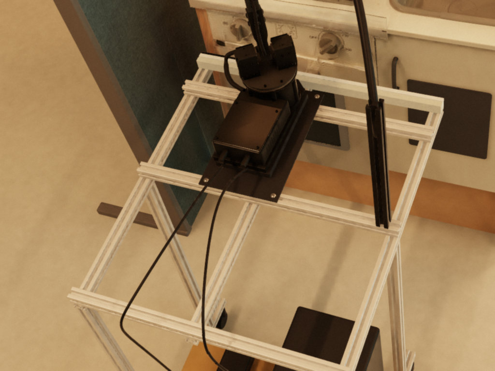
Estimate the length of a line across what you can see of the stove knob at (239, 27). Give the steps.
True size ≈ 4.4 cm
Edge pixels: (234, 19), (246, 38)
Size in the image = √((246 − 234)² + (38 − 19)²) = 22 px
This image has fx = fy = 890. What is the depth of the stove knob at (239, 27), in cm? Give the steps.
Depth = focal length × true size ÷ size in the image = 890 × 4.4 ÷ 22 = 178.0 cm
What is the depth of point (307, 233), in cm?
218.3
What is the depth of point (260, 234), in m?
2.20
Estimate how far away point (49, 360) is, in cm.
209.4
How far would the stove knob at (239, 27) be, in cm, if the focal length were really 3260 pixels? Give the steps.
Depth = focal length × true size ÷ size in the image = 3260 × 4.4 ÷ 22 = 652.0 cm
